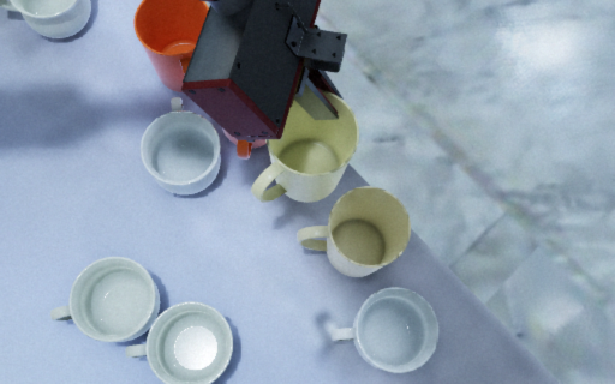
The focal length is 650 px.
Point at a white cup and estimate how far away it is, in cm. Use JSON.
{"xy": [199, 352], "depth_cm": 69.2}
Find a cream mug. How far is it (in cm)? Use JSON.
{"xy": [366, 228], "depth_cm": 74.2}
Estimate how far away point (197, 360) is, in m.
0.690
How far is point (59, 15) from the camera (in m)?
0.729
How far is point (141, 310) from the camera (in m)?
0.701
